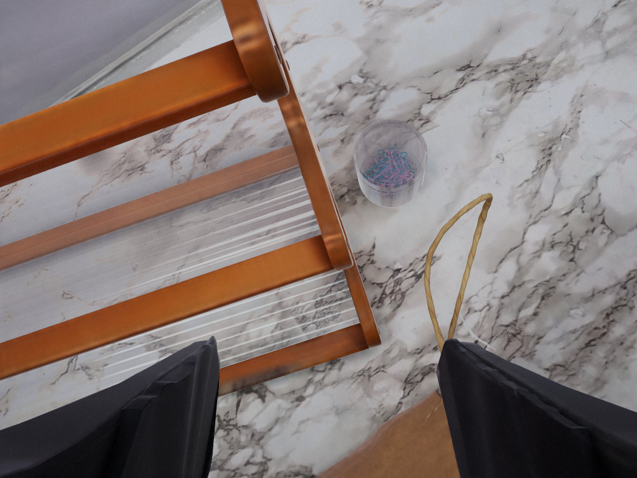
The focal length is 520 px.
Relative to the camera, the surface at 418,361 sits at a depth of 43 centimeters.
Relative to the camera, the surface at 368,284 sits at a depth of 45 centimeters.
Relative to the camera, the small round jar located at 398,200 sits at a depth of 44 centimeters.
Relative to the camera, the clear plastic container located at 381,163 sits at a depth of 42 centimeters.
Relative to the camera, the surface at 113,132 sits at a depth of 18 centimeters.
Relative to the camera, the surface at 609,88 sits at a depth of 46 centimeters.
